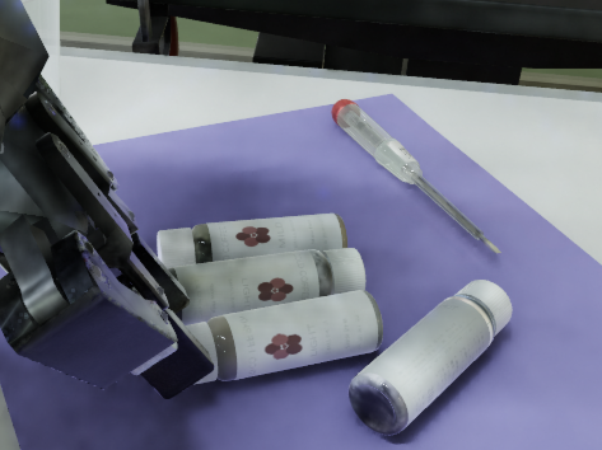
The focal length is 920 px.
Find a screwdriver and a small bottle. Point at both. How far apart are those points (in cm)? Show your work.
Screwdriver: pixel (371, 139), depth: about 47.0 cm
Small bottle: pixel (250, 340), depth: about 32.8 cm
Difference across the image: about 10.3 cm
Depth difference = 47.0 - 32.8 = 14.2 cm
Straight-line distance = sqrt(difference across the image^2 + depth difference^2) = sqrt(10.3^2 + 14.2^2) = 17.5 cm
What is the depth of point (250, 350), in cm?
32.7
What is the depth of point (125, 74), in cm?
55.4
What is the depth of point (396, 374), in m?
0.312
